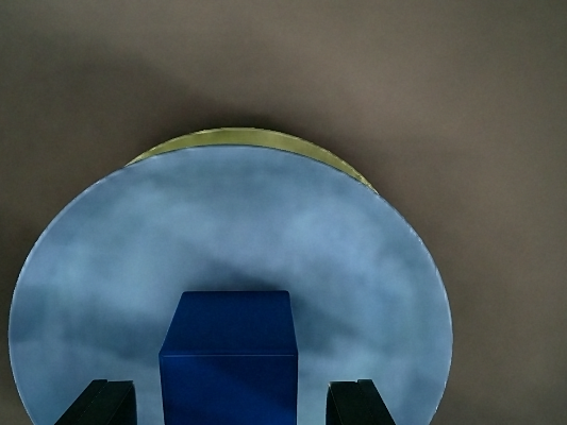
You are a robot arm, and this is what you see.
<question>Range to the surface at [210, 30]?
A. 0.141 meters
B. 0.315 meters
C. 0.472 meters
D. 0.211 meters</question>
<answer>D</answer>
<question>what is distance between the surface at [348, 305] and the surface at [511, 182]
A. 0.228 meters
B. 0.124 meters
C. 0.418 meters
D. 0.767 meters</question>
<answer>B</answer>
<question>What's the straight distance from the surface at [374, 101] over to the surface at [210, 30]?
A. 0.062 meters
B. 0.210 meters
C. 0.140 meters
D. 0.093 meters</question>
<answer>D</answer>
